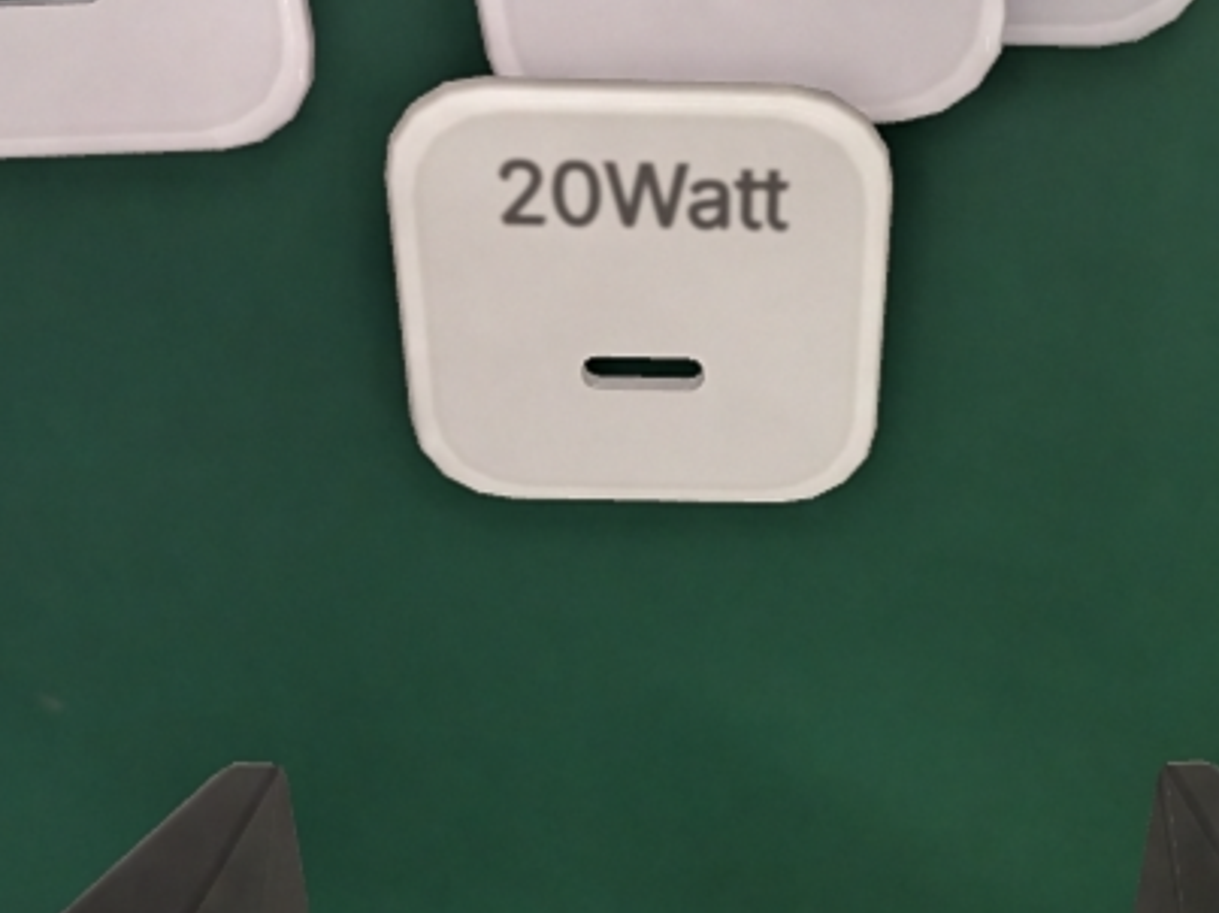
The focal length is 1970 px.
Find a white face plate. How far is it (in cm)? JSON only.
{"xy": [600, 252], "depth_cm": 12.6}
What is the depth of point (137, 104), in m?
0.121
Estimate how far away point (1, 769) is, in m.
0.151
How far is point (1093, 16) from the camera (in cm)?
12.1
